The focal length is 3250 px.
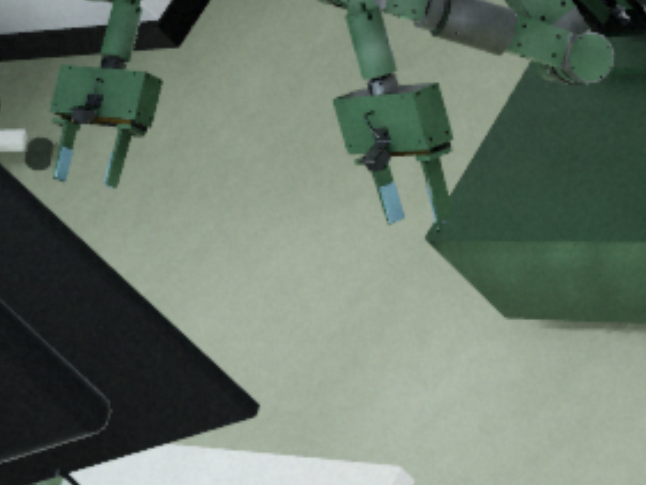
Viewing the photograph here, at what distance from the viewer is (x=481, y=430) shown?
478.1 cm

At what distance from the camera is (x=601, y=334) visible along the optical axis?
15.532 feet

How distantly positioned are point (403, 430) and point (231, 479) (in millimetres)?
1270

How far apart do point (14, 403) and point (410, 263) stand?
8.456 ft

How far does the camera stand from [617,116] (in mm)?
4590

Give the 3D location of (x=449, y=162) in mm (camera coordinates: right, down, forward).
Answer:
(208, -132, 5337)

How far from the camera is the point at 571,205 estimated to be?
452.2cm

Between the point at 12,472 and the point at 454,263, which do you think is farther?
the point at 454,263

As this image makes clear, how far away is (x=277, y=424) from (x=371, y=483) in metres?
1.71

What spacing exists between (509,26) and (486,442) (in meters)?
1.02

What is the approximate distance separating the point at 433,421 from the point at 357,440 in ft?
0.52

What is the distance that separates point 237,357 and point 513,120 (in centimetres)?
83.5

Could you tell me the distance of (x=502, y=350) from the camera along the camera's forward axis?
4.88m

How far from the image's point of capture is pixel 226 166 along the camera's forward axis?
5852 mm

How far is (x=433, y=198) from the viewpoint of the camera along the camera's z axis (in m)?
3.83

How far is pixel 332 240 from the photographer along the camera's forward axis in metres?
5.43

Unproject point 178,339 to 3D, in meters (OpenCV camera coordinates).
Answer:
(-0.116, 0.077, 2.597)

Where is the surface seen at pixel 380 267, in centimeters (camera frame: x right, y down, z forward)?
(9.3, 4.1, 526.9)

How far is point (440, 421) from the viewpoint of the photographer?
4.87 metres
